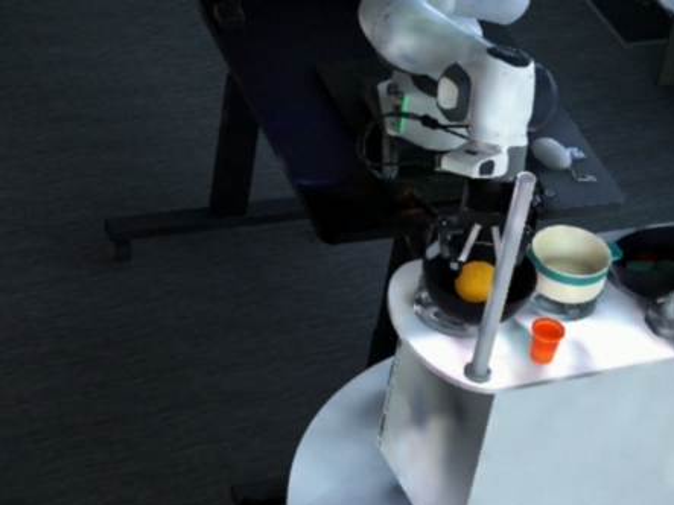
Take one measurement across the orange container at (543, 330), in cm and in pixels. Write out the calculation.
True size ≈ 6.7 cm
Edge pixels: (533, 360), (553, 319)
Apparent size = sqrt((553 - 533)^2 + (360 - 319)^2) = 46 px
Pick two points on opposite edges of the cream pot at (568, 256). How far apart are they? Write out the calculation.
True size ≈ 12.2 cm
Edge pixels: (531, 245), (603, 281)
Apparent size = sqrt((603 - 531)^2 + (281 - 245)^2) = 80 px
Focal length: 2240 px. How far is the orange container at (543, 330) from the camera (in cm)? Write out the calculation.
Depth = focal length * true size / apparent size = 2240 * 6.7 / 46 = 326.3 cm
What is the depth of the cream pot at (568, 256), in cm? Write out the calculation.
Depth = focal length * true size / apparent size = 2240 * 12.2 / 80 = 341.6 cm
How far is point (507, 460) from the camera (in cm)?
335.6
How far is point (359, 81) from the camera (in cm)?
432.7
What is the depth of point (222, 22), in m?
4.41
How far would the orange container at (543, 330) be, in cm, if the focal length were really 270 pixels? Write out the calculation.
Depth = focal length * true size / apparent size = 270 * 6.7 / 46 = 39.3 cm
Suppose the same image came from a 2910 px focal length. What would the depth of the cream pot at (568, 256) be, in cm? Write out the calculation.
Depth = focal length * true size / apparent size = 2910 * 12.2 / 80 = 443.8 cm
